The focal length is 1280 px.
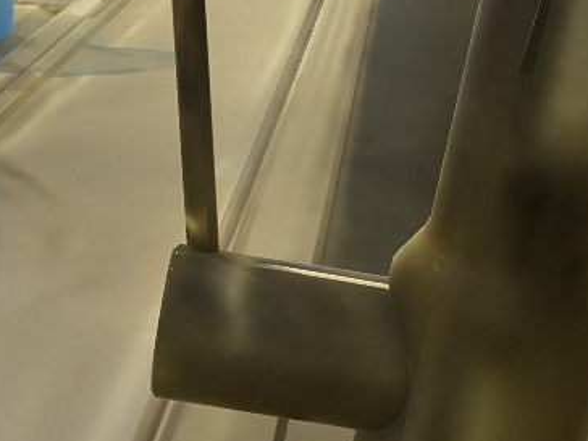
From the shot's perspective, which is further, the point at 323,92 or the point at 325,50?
the point at 325,50

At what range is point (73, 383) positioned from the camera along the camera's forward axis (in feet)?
0.971

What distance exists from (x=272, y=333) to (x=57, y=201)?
20.4 centimetres

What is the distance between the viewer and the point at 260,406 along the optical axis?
0.213m

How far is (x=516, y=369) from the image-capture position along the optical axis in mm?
199

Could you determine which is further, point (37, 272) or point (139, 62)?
point (139, 62)

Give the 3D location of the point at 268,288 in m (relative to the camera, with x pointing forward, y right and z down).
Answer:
(0.210, -0.004, 0.011)

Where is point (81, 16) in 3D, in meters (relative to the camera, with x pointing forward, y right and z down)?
(0.604, -0.100, -0.096)

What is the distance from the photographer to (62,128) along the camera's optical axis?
461mm

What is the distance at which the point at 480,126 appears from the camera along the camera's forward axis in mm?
197

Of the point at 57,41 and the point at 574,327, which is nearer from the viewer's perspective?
the point at 574,327

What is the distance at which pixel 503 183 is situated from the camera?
195 mm

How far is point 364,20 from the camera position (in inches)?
25.86

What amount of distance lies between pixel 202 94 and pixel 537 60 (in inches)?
2.20

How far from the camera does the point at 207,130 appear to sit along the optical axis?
0.214 meters

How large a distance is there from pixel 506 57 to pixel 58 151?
0.271m

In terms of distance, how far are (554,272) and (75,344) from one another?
150 mm
